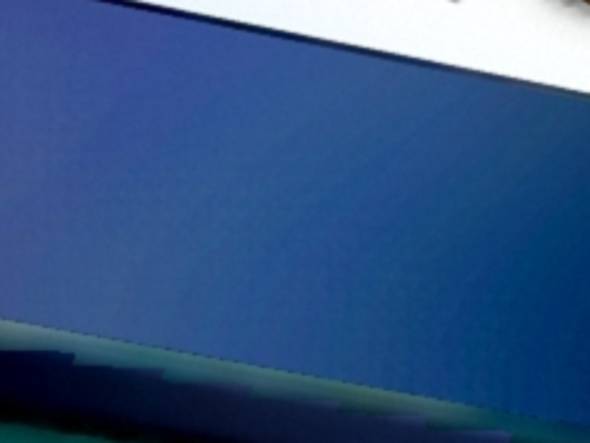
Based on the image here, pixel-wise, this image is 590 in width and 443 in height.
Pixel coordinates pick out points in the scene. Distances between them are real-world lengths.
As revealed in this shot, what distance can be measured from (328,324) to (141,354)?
2.2 centimetres

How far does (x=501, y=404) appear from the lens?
0.339 meters

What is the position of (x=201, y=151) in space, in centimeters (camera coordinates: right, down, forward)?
(-1.0, -0.8, 36.9)

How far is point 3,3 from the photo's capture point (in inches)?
15.22

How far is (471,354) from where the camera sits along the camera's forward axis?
0.346m

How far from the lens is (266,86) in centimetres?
38.5

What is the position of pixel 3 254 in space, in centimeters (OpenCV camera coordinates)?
(-2.9, 0.3, 34.2)

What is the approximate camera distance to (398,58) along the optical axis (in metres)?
0.399

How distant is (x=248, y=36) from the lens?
394 millimetres

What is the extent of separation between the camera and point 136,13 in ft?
1.287

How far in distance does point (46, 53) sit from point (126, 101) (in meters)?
0.012

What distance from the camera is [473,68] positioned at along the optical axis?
421 millimetres

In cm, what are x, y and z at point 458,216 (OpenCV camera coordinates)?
(1.8, -0.1, 37.0)

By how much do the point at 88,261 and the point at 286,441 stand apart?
1.10 inches

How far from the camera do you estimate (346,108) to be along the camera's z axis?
385 millimetres

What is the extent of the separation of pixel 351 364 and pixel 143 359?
2.2cm
